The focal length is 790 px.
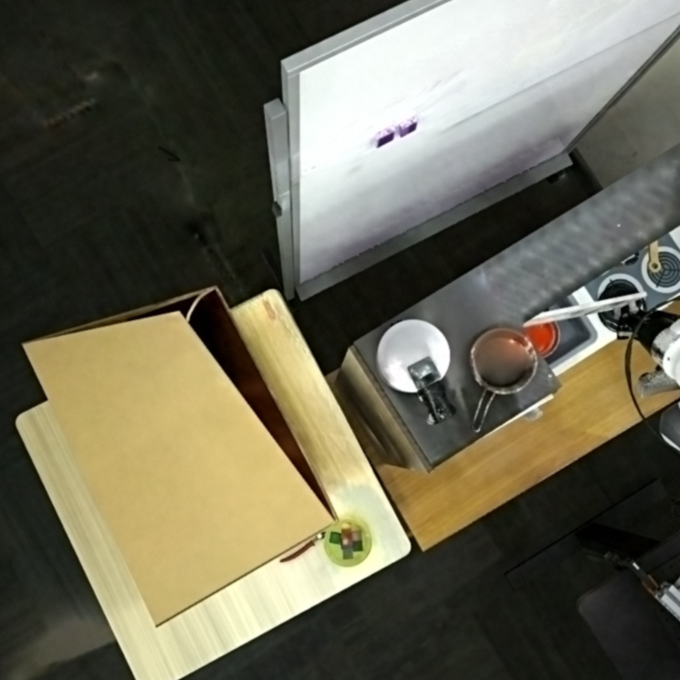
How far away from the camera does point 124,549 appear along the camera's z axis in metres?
1.668

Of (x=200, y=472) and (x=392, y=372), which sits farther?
(x=200, y=472)

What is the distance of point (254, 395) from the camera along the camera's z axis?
1732 mm

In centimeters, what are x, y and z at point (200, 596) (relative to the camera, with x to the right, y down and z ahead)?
(-29.5, 54.1, 166.1)

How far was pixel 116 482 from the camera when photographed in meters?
1.686

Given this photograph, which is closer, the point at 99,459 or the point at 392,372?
the point at 392,372

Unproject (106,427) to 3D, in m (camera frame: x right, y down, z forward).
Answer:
(-0.504, 0.189, 1.700)

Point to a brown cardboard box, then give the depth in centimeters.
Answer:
[171,432], 170.4 centimeters

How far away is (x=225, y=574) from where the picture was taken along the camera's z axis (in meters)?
1.669

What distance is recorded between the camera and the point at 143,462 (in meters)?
1.694

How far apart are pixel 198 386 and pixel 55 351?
0.321 m

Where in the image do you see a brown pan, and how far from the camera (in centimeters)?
(499,352), 154.1 centimeters

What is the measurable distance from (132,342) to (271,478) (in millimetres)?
425

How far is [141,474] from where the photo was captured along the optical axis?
1.690 m

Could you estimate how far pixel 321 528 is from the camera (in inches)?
66.52

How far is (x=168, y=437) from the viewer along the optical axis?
1.703 metres

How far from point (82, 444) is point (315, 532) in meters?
0.534

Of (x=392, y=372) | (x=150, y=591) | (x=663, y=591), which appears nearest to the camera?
(x=392, y=372)

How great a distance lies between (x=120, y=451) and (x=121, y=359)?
7.86 inches
